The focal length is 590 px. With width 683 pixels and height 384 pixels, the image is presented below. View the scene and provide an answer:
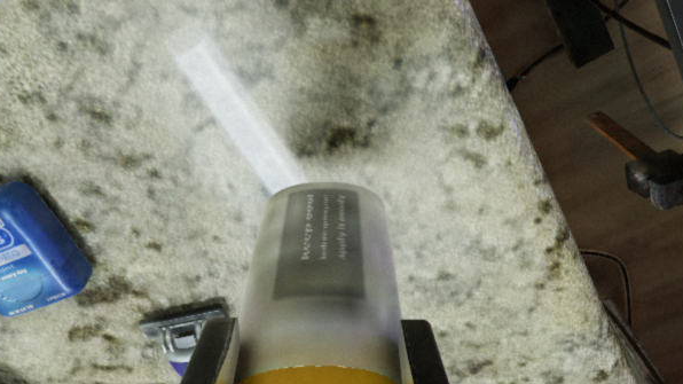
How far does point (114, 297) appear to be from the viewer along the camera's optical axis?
26.2 centimetres

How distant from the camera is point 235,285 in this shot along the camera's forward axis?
10.23 inches

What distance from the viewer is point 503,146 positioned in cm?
22.8

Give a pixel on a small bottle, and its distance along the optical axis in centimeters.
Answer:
(322, 271), 15.2 centimeters

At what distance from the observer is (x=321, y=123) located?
0.222 metres

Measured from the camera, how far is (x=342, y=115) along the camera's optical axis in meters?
0.221

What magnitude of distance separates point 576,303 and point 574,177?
1004 millimetres

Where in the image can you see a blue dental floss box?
[6,252]

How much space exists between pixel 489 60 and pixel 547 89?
96.0 centimetres

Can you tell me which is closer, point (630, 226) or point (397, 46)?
point (397, 46)

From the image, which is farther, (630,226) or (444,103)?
(630,226)

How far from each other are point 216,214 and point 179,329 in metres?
0.062

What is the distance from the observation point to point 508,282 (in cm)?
26.0

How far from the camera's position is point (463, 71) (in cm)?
21.3

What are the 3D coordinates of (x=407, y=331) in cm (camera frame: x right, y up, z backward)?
(1.4, -3.0, -12.7)

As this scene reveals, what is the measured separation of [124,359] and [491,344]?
17.4 centimetres

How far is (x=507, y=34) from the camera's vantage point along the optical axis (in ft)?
3.462

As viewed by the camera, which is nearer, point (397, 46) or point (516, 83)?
point (397, 46)

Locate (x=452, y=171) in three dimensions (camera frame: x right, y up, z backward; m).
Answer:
(0.044, 0.008, -0.233)
